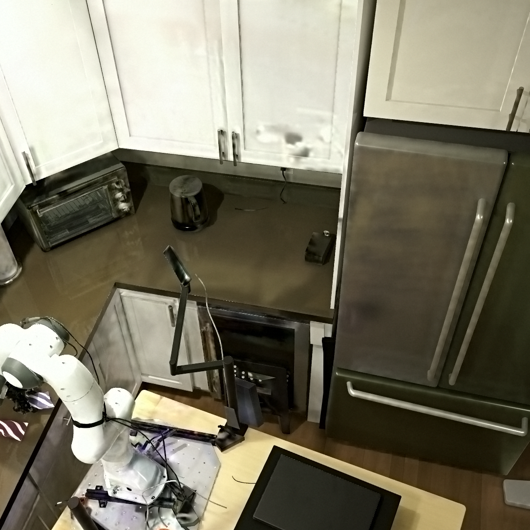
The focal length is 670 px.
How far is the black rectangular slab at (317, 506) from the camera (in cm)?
204.6
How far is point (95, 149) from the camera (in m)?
2.642
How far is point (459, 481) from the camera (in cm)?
312.6
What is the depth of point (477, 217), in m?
1.936
